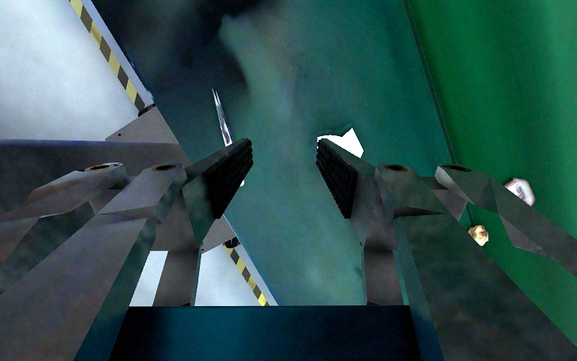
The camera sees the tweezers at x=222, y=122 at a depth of 22 centimeters.
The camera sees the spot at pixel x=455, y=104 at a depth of 22 centimeters.
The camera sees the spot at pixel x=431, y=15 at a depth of 20 centimeters.
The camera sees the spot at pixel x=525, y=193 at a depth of 24 centimeters.
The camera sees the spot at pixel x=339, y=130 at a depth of 23 centimeters.
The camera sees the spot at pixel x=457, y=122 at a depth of 23 centimeters.
